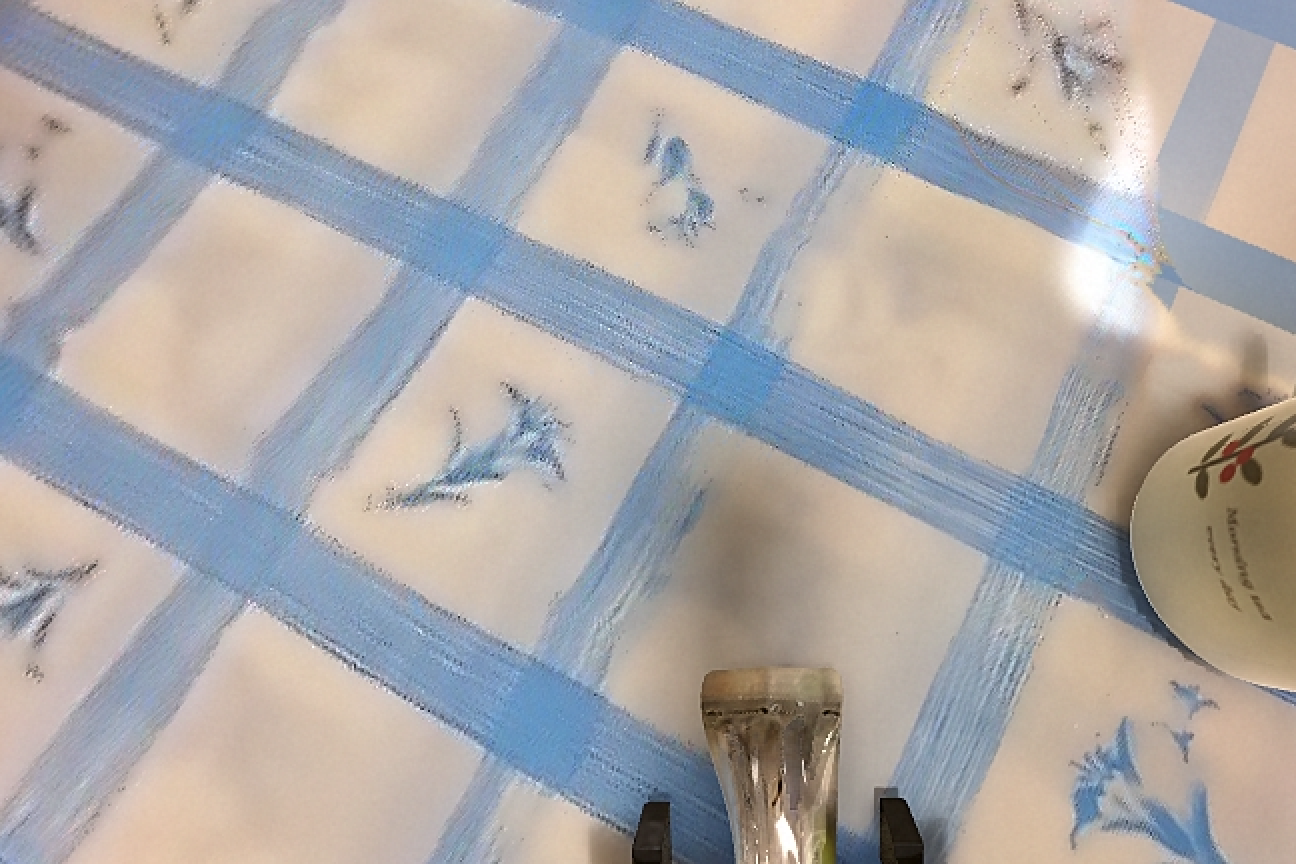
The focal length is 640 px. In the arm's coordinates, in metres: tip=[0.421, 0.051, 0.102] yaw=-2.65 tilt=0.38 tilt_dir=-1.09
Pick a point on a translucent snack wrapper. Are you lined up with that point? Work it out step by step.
Translucent snack wrapper: pixel (769, 717)
Spot straight below the gripper: (774, 827)
Error right in the image ≈ 0.000 m
Error up in the image ≈ 0.031 m
Image right, in the arm's axes = (cos(yaw), sin(yaw)) = (cos(-2.65), sin(-2.65)) = (-0.882, -0.472)
Image up, in the arm's axes = (-sin(yaw), cos(yaw)) = (0.472, -0.882)
Move = error right × image right + error up × image up = 0.000 × (-0.882, -0.472) + 0.031 × (0.472, -0.882) = (0.015, -0.027) m
New position = tip + move = (0.421, 0.051) + (0.015, -0.027) = (0.436, 0.024) m
Length of the move = √(0.015² + (-0.027)²) = 0.031 m
Lined up (within 0.02 m)? 0.031 ≥ 0.02, so no
